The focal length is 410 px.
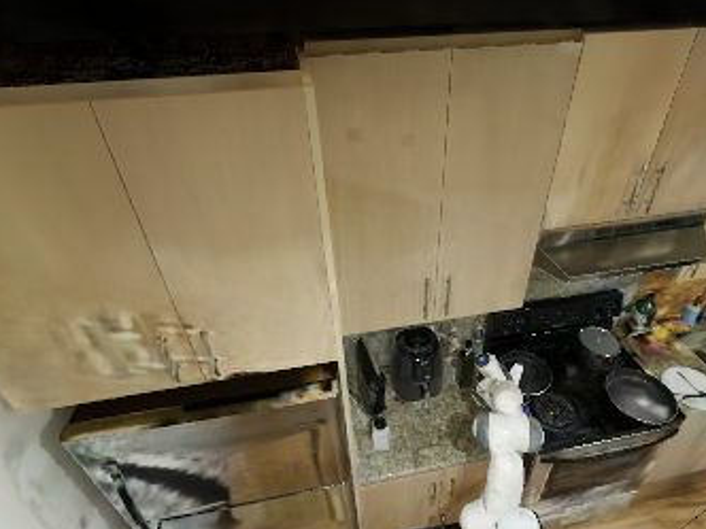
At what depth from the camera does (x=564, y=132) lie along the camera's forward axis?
4.315 ft

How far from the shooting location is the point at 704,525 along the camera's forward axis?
7.503 ft

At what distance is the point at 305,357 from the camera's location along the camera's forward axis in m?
1.22

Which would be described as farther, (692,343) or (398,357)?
(692,343)

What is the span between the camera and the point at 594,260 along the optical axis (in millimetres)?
1543

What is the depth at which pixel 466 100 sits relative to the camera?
4.004ft

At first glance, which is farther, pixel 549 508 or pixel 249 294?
pixel 549 508

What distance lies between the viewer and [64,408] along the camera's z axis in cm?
148.5

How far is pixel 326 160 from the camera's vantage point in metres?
1.28

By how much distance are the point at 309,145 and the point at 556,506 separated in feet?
7.72

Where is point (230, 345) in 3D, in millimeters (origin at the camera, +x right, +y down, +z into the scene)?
(-314, 216, 1152)

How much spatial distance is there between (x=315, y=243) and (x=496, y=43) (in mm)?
788

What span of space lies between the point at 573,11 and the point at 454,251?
0.94m

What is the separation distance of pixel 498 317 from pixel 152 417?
1.61m

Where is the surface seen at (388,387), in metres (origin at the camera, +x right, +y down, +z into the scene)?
(0.216, 0.652, 2.193)

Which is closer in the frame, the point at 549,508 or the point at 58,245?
the point at 58,245

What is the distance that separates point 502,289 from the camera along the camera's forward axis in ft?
5.54
